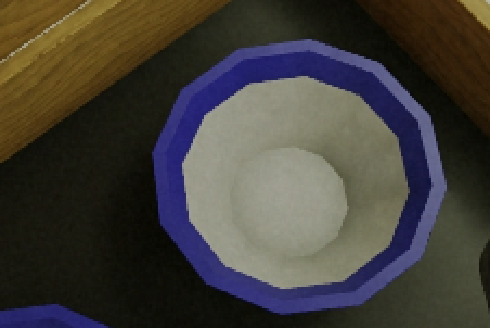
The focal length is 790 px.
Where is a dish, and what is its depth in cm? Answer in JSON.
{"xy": [269, 209], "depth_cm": 25.8}
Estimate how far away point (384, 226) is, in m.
0.233
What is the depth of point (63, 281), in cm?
26.5
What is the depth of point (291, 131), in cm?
25.9
